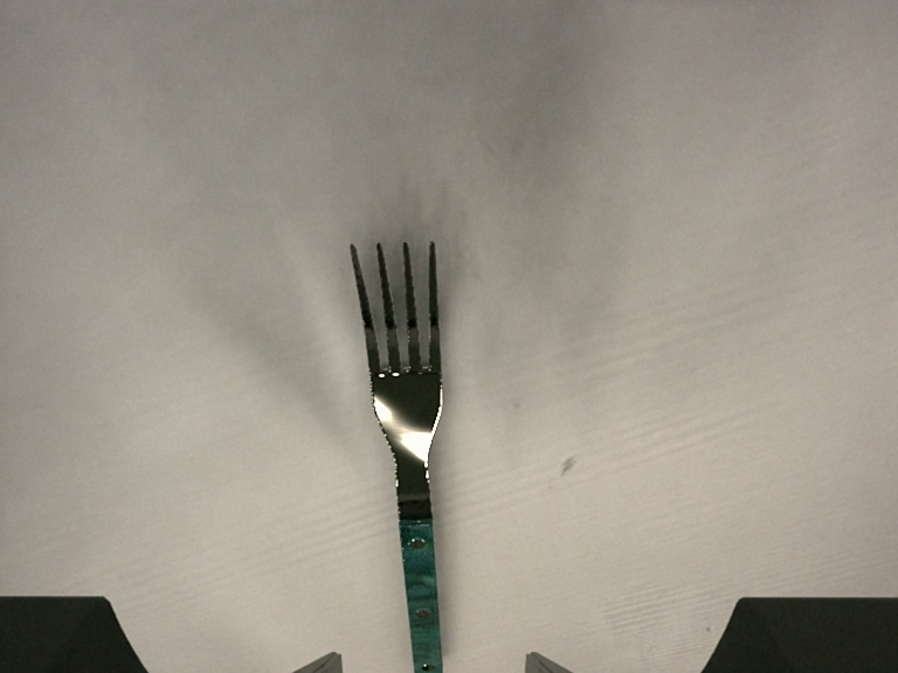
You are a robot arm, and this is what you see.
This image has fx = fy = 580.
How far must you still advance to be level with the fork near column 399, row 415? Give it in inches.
2.1
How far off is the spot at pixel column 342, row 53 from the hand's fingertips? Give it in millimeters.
150
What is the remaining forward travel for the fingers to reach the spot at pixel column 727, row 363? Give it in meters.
0.059
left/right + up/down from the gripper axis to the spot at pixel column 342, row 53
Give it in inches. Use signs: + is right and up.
-0.8, 5.7
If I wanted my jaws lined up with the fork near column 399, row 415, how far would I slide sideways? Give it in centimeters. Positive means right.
-1.1
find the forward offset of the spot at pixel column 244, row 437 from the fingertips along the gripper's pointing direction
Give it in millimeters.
58
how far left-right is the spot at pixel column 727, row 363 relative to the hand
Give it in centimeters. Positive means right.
9.2
